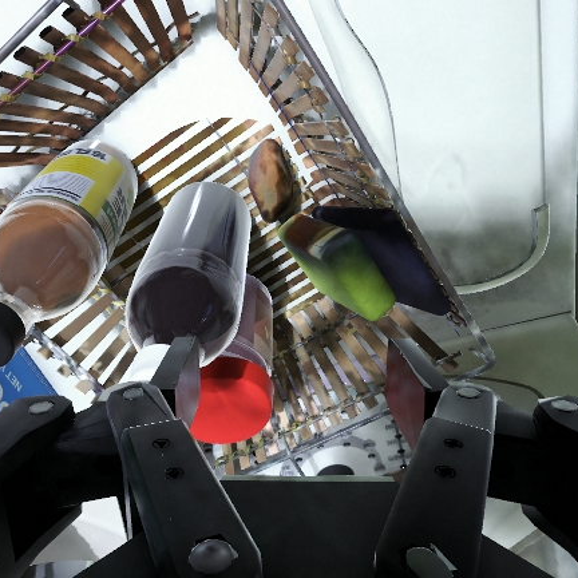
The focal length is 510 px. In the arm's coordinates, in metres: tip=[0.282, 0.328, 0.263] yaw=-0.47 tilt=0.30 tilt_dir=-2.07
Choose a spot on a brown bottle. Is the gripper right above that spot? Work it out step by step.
Brown bottle: pixel (66, 242)
Spot straight below the gripper: (283, 140)
Error right in the image ~ -0.113 m
Error up in the image ~ -0.015 m
Image right, in the arm's axes = (cos(yaw), sin(yaw)) = (cos(-0.47), sin(-0.47)) = (0.892, -0.453)
Image up, in the arm's axes = (-sin(yaw), cos(yaw)) = (0.453, 0.892)
Move = error right * image right + error up * image up = -0.113 * (0.892, -0.453) + (-0.015) * (0.453, 0.892) = (-0.108, 0.038) m
New position = tip + move = (0.282, 0.328) + (-0.108, 0.038) = (0.174, 0.366) m
Length of the move = sqrt((-0.108)**2 + 0.038**2) = 0.114 m
Lined up (within 0.02 m)? 0.114 >= 0.02, so no
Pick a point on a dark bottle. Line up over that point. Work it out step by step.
Dark bottle: pixel (194, 284)
Spot straight below the gripper: (283, 140)
Error right in the image ~ -0.047 m
Error up in the image ~ -0.035 m
Image right, in the arm's axes = (cos(yaw), sin(yaw)) = (cos(-0.47), sin(-0.47)) = (0.892, -0.453)
Image up, in the arm's axes = (-sin(yaw), cos(yaw)) = (0.453, 0.892)
Move = error right * image right + error up * image up = -0.047 * (0.892, -0.453) + (-0.035) * (0.453, 0.892) = (-0.058, -0.010) m
New position = tip + move = (0.282, 0.328) + (-0.058, -0.010) = (0.224, 0.318) m
Length of the move = sqrt((-0.058)**2 + (-0.010)**2) = 0.059 m
Lined up to begin with (within 0.02 m)? 0.059 >= 0.02, so no
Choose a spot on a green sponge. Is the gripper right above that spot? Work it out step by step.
Green sponge: pixel (344, 281)
Spot straight below the gripper: (283, 140)
Error right in the image ~ 0.040 m
Error up in the image ~ -0.067 m
Image right, in the arm's axes = (cos(yaw), sin(yaw)) = (cos(-0.47), sin(-0.47)) = (0.892, -0.453)
Image up, in the arm's axes = (-sin(yaw), cos(yaw)) = (0.453, 0.892)
Move = error right * image right + error up * image up = 0.040 * (0.892, -0.453) + (-0.067) * (0.453, 0.892) = (0.005, -0.078) m
New position = tip + move = (0.282, 0.328) + (0.005, -0.078) = (0.287, 0.250) m
Length of the move = sqrt(0.005**2 + (-0.078)**2) = 0.078 m
Lined up (within 0.02 m)? 0.078 >= 0.02, so no
